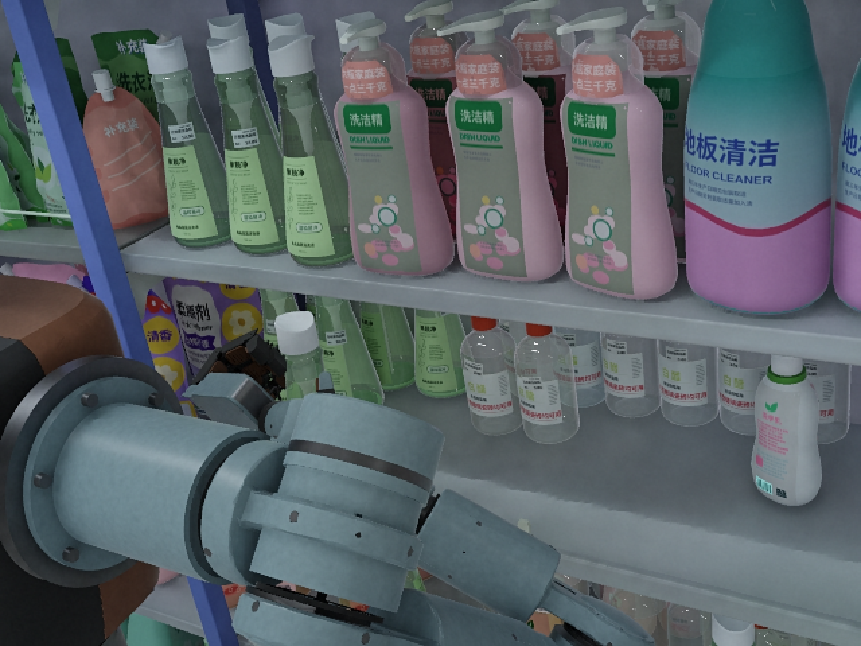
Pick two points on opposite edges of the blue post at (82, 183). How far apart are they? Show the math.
Actual size: about 4.0 cm
Opposite edges: (62, 190), (97, 179)
Apparent size = sqrt((97 - 62)^2 + (190 - 179)^2) = 37 px
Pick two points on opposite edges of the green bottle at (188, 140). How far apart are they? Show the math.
Actual size: about 22.9 cm
Opposite edges: (173, 39), (205, 247)
Apparent size = sqrt((205 - 173)^2 + (247 - 39)^2) = 210 px
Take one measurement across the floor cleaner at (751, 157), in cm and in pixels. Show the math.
Actual size: about 11.3 cm
Opposite edges: (683, 157), (832, 157)
Apparent size = 832 - 683 = 149 px
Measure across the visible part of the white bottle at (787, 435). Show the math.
Actual size: about 6.0 cm
Opposite edges: (756, 435), (816, 435)
Apparent size = 816 - 756 = 60 px
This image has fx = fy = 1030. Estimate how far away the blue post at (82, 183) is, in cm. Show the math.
Depth = focal length * actual size / apparent size = 1030 * 4.0 / 37 = 111.4 cm
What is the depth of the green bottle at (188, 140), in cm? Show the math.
Depth = focal length * actual size / apparent size = 1030 * 22.9 / 210 = 112.3 cm
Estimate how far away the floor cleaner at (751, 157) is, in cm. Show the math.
Depth = focal length * actual size / apparent size = 1030 * 11.3 / 149 = 78.1 cm
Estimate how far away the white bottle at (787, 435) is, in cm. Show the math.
Depth = focal length * actual size / apparent size = 1030 * 6.0 / 60 = 103.0 cm
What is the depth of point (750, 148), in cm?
78.5
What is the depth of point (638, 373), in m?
1.253
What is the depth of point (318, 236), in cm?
105.9
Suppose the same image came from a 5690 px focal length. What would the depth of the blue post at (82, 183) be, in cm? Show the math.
Depth = focal length * actual size / apparent size = 5690 * 4.0 / 37 = 615.1 cm
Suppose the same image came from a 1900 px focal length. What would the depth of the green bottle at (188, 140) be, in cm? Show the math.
Depth = focal length * actual size / apparent size = 1900 * 22.9 / 210 = 207.2 cm
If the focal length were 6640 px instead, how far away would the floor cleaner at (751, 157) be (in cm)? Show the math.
Depth = focal length * actual size / apparent size = 6640 * 11.3 / 149 = 503.6 cm
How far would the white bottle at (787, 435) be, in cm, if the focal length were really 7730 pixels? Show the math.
Depth = focal length * actual size / apparent size = 7730 * 6.0 / 60 = 773.0 cm
